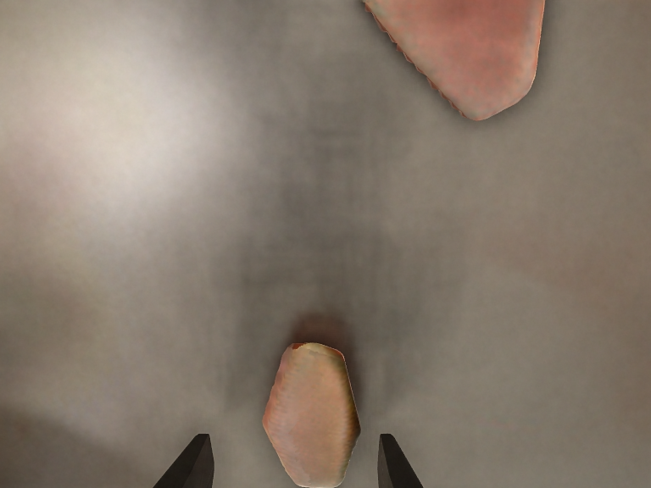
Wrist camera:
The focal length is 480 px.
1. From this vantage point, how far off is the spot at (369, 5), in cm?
8.4 cm
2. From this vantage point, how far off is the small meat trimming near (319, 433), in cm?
12.8 cm
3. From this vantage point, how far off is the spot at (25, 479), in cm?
15.1 cm
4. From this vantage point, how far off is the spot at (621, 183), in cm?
10.3 cm
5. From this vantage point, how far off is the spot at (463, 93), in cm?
9.0 cm
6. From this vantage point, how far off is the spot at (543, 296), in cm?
11.7 cm
